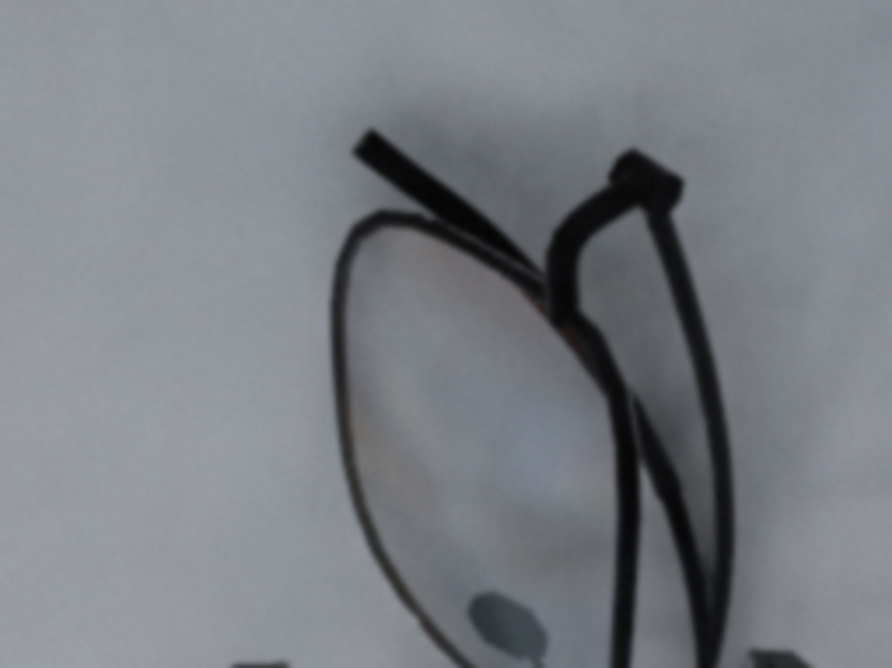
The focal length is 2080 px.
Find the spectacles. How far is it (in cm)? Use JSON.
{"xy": [432, 316], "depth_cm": 16.4}
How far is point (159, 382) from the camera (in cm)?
18.7
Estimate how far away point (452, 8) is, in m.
0.156
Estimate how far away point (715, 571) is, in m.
0.197
